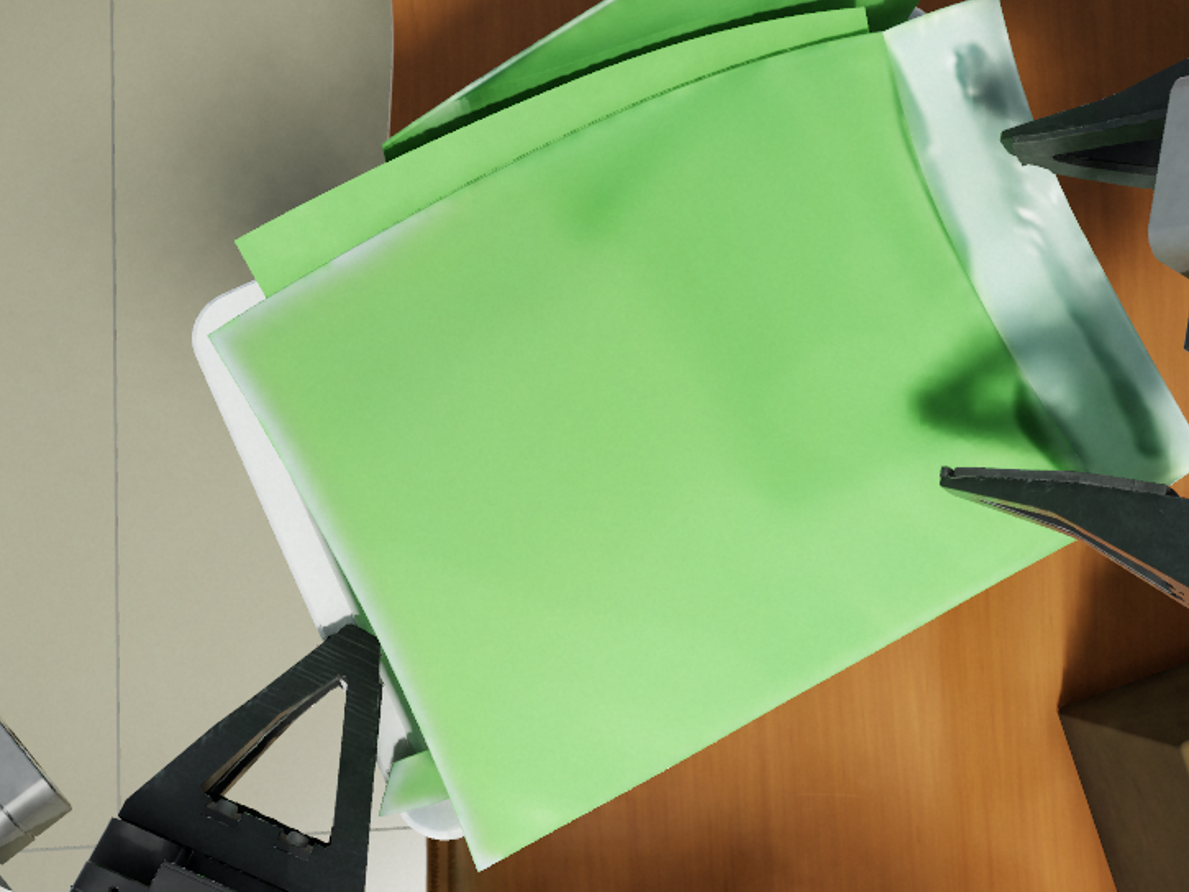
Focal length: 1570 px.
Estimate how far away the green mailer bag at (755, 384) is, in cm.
46.8
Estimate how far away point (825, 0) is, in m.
0.471
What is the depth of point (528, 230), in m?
0.427
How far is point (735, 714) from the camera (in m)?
0.440
